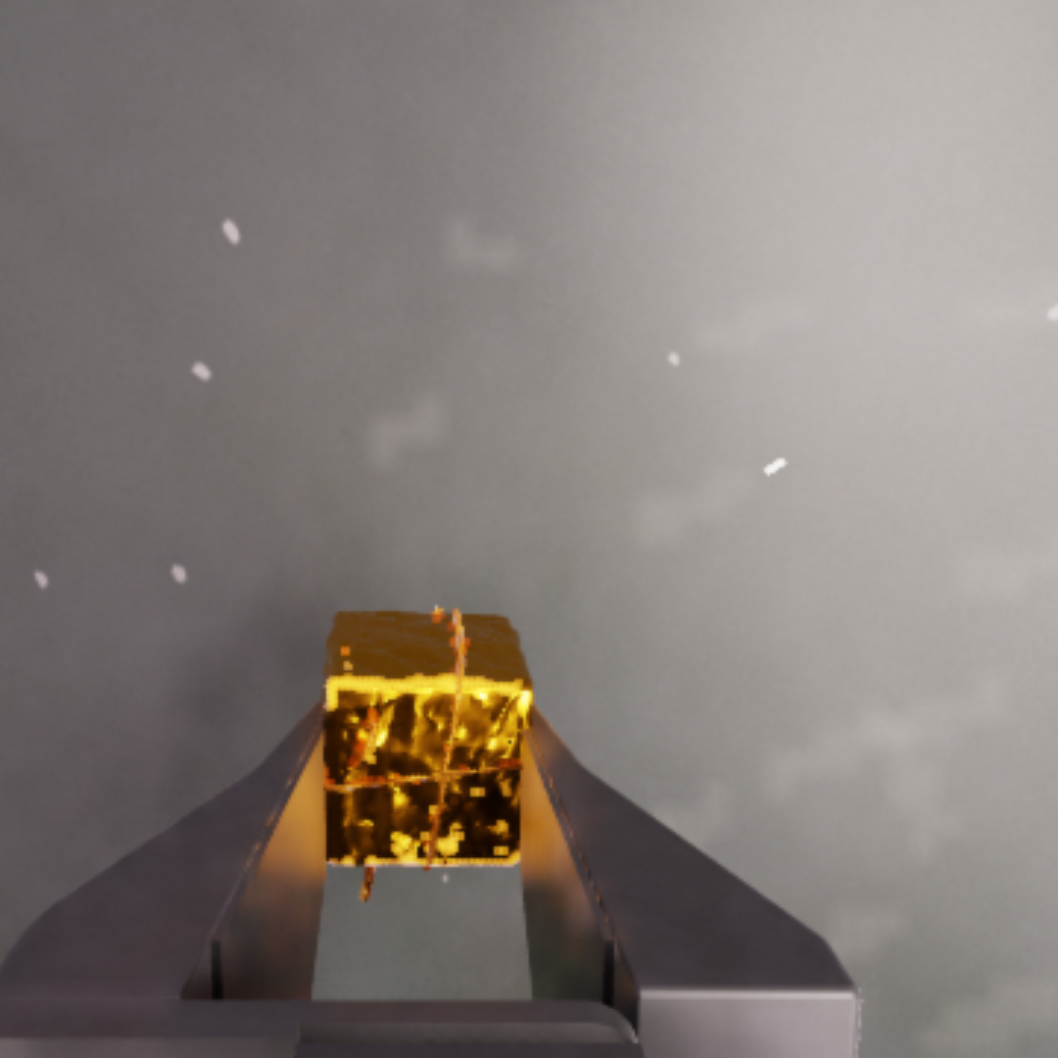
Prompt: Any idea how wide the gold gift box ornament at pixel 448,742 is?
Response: 3.1 centimeters.

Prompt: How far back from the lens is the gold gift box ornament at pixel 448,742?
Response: 15.1 centimeters.

